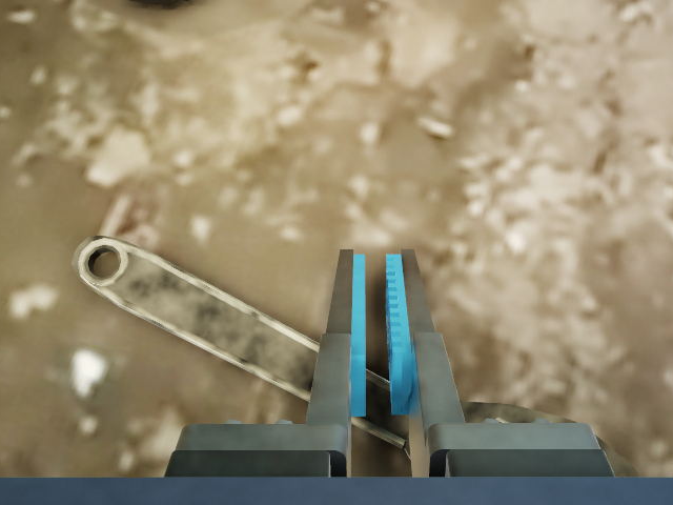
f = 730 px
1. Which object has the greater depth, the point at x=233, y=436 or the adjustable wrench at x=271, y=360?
The adjustable wrench at x=271, y=360.
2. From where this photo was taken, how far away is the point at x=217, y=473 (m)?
0.104 metres.
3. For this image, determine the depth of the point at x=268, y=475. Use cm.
10.4 centimetres.
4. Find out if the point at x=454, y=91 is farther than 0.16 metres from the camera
Yes.
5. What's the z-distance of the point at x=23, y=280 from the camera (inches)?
8.4 inches.
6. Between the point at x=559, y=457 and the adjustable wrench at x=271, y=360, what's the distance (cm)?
10.5 centimetres.
